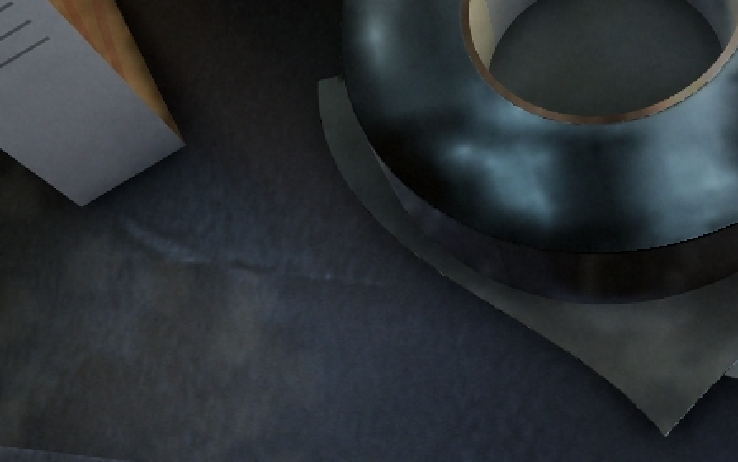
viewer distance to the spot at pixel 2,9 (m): 0.261
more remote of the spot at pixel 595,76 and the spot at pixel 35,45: spot at pixel 595,76
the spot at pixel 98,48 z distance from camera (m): 0.296
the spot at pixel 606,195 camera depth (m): 0.260
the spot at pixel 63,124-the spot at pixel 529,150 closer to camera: spot at pixel 529,150
